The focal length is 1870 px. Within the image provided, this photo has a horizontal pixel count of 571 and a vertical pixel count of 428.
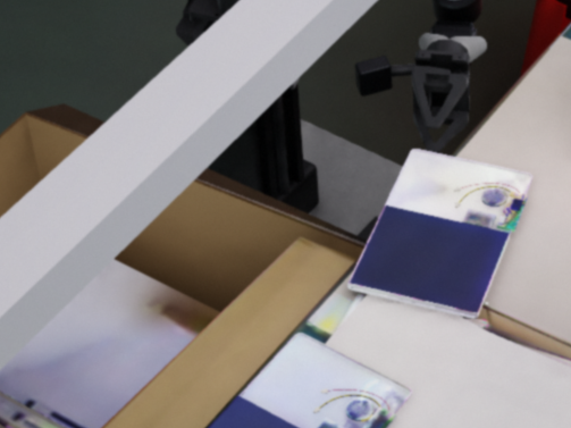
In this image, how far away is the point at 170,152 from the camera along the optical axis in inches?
42.93

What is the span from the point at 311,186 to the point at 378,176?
0.138 metres

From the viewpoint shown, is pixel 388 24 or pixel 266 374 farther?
pixel 388 24

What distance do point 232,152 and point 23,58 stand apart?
896mm

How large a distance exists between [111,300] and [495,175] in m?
0.548

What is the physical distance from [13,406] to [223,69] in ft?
4.151

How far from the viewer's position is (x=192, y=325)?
2.384m

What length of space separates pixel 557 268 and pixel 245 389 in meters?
0.385

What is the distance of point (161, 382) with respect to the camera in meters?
2.111

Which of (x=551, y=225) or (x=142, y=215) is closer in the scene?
(x=142, y=215)

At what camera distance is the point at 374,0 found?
122.8cm

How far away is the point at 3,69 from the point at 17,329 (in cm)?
254.2

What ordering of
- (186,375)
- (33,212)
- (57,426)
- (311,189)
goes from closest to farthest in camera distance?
(33,212), (186,375), (57,426), (311,189)

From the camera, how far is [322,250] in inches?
88.14

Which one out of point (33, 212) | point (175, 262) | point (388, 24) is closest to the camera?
point (33, 212)

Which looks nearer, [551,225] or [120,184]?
[120,184]

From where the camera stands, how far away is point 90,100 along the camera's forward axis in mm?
3444

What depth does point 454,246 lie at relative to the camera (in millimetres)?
2095

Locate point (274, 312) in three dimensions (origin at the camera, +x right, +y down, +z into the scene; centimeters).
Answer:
(-1.3, 11.5, 217.3)

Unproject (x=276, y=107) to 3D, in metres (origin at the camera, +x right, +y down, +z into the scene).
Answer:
(-0.013, -0.155, 2.707)

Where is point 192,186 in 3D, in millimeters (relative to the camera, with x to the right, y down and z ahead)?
(-116, -34, 2350)

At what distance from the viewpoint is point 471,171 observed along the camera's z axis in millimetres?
2196

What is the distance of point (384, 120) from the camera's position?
3.360 m
